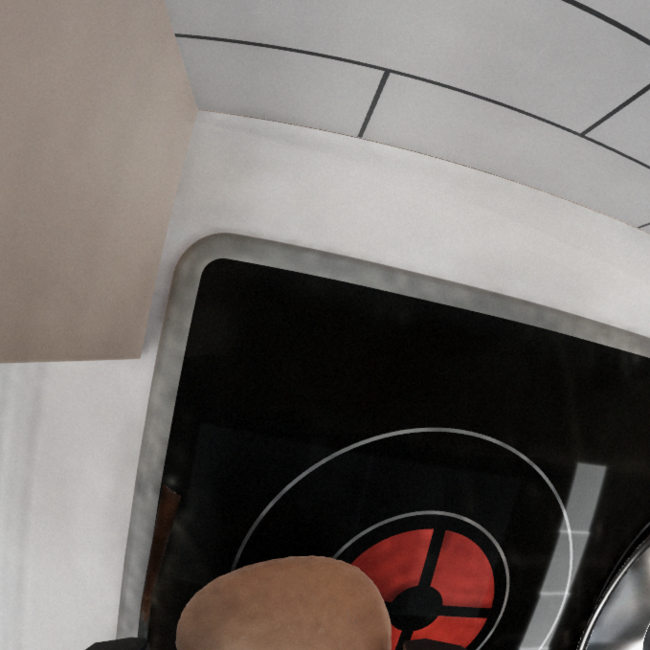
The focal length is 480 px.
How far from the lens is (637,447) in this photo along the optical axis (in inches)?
5.16

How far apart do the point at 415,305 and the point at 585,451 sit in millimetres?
70

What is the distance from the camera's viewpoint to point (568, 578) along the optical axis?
0.126 metres

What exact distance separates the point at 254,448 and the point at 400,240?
68 mm

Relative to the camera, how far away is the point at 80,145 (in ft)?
0.209

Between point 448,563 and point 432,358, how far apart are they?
59 mm

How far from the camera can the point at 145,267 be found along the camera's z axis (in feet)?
0.366

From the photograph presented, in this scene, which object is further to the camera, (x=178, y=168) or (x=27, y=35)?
(x=178, y=168)

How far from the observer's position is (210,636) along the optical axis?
8.2cm

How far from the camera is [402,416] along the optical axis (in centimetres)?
12.3

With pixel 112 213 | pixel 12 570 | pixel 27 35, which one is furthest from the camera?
pixel 12 570

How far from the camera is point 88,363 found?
120 millimetres

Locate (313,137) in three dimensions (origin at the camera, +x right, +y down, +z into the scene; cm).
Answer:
(-0.3, -5.3, 13.0)

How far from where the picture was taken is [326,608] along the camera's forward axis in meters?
0.087

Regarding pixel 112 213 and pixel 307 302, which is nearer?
pixel 112 213

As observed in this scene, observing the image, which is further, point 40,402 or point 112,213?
point 40,402

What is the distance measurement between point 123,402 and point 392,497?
0.076 meters

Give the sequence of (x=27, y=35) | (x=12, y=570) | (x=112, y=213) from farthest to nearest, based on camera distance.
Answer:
(x=12, y=570) > (x=112, y=213) > (x=27, y=35)

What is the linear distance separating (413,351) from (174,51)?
94 millimetres

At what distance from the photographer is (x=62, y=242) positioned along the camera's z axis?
66mm

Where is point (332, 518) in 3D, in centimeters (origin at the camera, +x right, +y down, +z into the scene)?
(0.3, 5.1, 12.0)

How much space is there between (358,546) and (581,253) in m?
0.110

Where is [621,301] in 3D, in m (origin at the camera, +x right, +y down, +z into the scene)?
(0.097, -0.008, 0.137)
